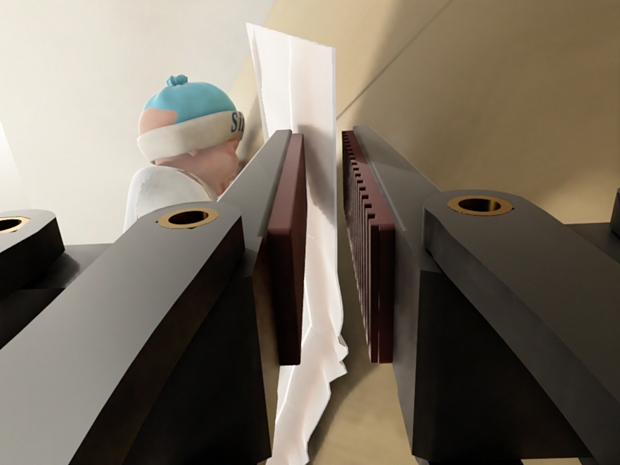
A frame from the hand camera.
Tell me the along-axis distance from the gripper's tips to the point at column 562, row 42. Use a full sentence.
The point at column 562, row 42 lies ahead of the gripper tips, along the gripper axis, by 18 millimeters.
How far must you still advance to be level with the point at column 591, row 8? Use a full sentence.
The point at column 591, row 8 lies ahead of the gripper tips, along the gripper axis, by 15 millimeters.
how much left or right till im lined up with the point at column 611, row 4
Use a full sentence.
To be in line with the point at column 611, row 4, the fingertips should slide 72 millimeters right.
